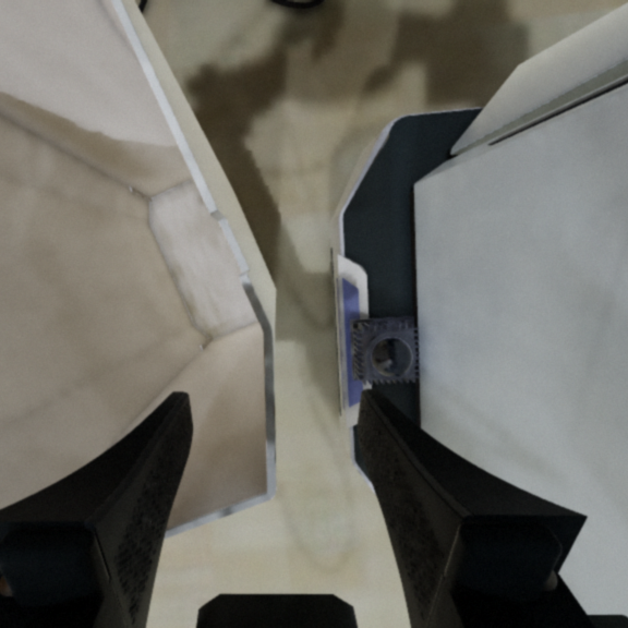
Where is point column 128, row 64 left-right relative to the gripper fingers, and how far? Tell me briefly. Answer: 12.7 cm to the left, roughly.
how far left right up down to get on point column 619, row 86
Tell me briefly. Answer: 17.1 cm to the right and 12.4 cm up.
In the gripper's camera frame: up or down to point at point column 128, row 64? Answer in a sentence. Answer: Head up to aim at point column 128, row 64.
